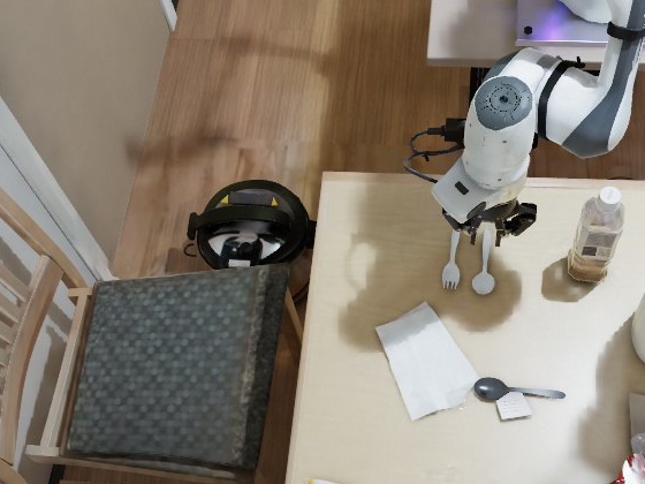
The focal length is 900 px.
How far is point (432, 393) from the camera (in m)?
1.39
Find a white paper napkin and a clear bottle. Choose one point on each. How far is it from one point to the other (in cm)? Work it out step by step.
White paper napkin: at (431, 347), depth ~ 142.5 cm
Clear bottle: at (600, 247), depth ~ 134.9 cm
Offset in the image plane ~ 28.9 cm
Depth offset = 142.5 - 134.9 = 7.6 cm
Distance = sqrt(offset in the image plane**2 + depth offset**2) = sqrt(28.9**2 + 7.6**2) = 29.9 cm
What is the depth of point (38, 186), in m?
1.99
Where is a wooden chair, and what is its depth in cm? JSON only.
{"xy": [61, 409], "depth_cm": 182.7}
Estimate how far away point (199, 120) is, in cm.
266.8
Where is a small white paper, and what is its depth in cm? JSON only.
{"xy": [514, 403], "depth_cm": 136.0}
